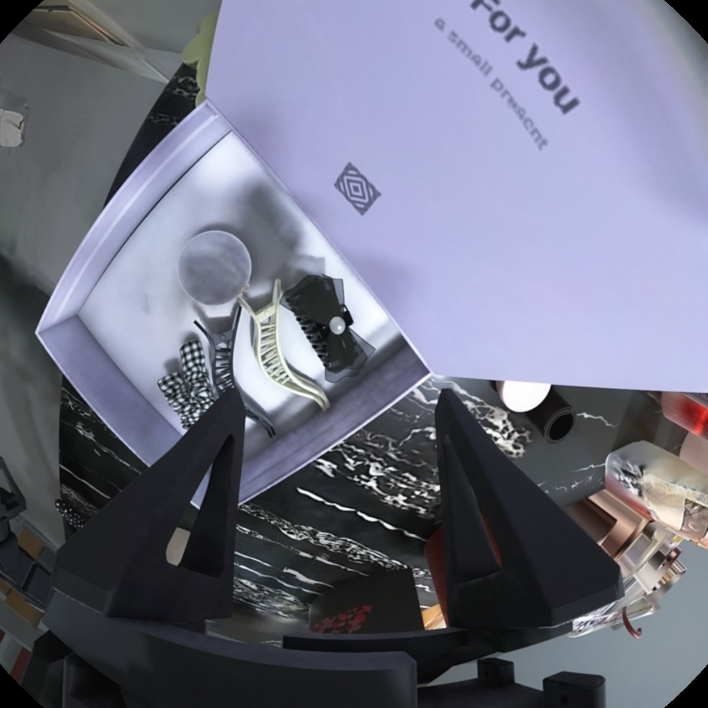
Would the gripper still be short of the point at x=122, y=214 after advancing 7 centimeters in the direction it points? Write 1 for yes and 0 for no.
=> 1
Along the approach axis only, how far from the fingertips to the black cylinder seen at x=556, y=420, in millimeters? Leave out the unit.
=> 81
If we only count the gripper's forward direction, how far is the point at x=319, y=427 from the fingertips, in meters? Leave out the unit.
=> 0.07
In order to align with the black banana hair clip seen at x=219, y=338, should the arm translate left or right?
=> left
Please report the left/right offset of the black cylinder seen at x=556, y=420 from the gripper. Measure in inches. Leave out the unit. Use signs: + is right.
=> 8
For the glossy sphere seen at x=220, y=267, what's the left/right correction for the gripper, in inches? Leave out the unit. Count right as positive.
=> -3
